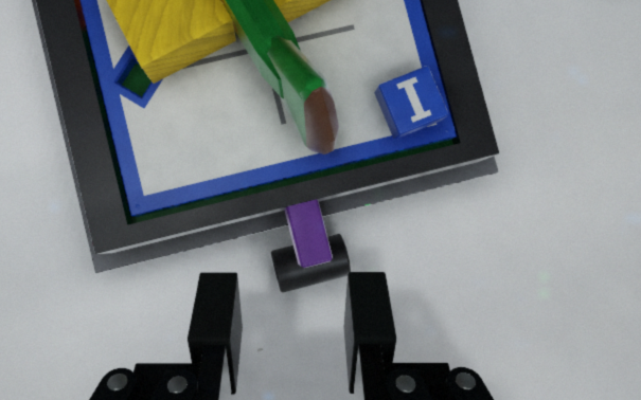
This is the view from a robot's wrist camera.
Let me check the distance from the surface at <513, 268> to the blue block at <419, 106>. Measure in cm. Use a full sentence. In the real scene, the surface at <513, 268> and the blue block at <419, 106> are separated by 9 cm, point to point.
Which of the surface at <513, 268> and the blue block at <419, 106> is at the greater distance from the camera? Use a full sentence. Comparing the surface at <513, 268> with the blue block at <419, 106>, the object at greater depth is the surface at <513, 268>.
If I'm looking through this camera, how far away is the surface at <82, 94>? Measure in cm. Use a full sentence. Measured from the camera, the surface at <82, 94> is 16 cm away.
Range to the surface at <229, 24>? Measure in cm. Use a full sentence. In this image, the depth of the surface at <229, 24> is roughly 15 cm.
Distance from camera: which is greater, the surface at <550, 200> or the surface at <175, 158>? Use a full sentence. Out of the surface at <550, 200> and the surface at <175, 158>, the one further from the camera is the surface at <550, 200>.
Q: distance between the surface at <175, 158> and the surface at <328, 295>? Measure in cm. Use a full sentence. The surface at <328, 295> lies at a distance from the surface at <175, 158> of about 8 cm.
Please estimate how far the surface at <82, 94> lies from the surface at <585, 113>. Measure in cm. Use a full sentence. The direct distance between the surface at <82, 94> and the surface at <585, 113> works out to 19 cm.
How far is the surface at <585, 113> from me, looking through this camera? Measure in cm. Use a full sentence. The camera is separated from the surface at <585, 113> by 23 cm.
